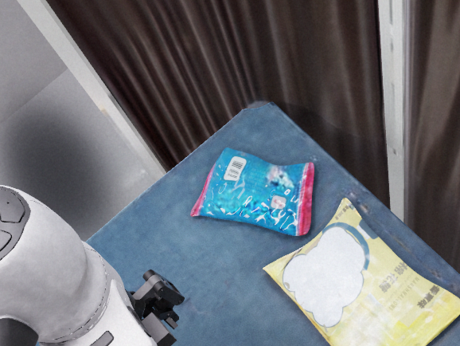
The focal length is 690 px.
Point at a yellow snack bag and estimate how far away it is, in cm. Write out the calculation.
Location: (355, 292)
Edges: (319, 331), (401, 260)
Size in pixels = sqrt((401 - 319)^2 + (331 - 260)^2) = 108 px
Real size: about 15.8 cm
Distance from the camera = focal length * real size / size in pixels = 690 * 15.8 / 108 = 100.9 cm
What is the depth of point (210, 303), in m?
1.07
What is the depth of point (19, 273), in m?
0.46
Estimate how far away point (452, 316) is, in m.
0.96
